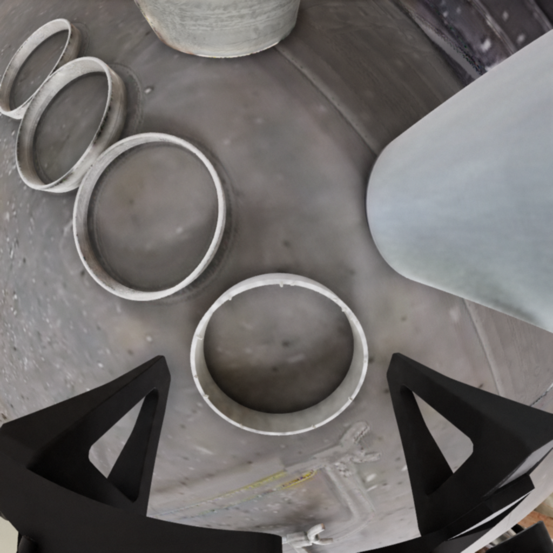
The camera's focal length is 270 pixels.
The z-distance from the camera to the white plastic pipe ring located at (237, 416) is 11 cm.
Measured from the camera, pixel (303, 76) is 10 cm away.
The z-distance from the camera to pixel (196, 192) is 11 cm.
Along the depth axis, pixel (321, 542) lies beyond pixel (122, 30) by 4 cm.
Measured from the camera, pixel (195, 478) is 14 cm away.
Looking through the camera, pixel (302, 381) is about 12 cm away.
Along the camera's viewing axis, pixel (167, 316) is 12 cm out.
